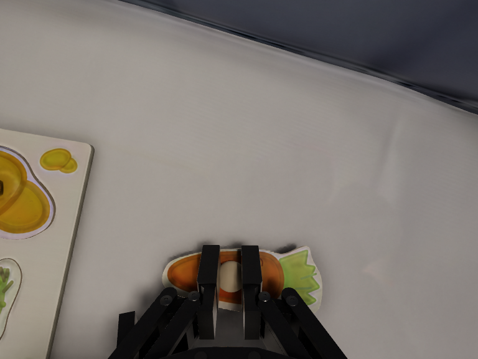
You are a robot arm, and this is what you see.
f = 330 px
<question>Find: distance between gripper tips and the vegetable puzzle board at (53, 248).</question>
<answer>9.3 cm</answer>
